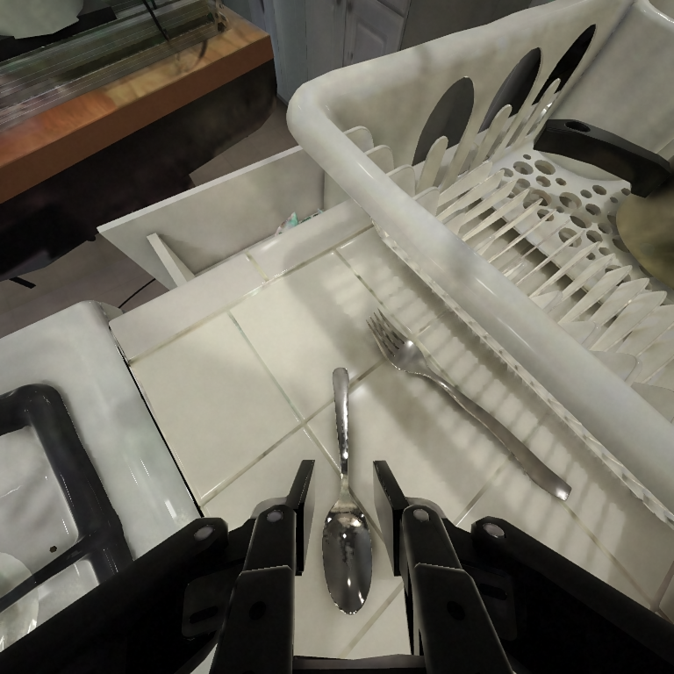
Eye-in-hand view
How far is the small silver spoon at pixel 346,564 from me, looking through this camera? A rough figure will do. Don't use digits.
thirteen centimetres
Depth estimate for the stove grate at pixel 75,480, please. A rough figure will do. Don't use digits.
fourteen centimetres
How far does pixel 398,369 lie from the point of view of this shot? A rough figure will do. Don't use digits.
seventeen centimetres
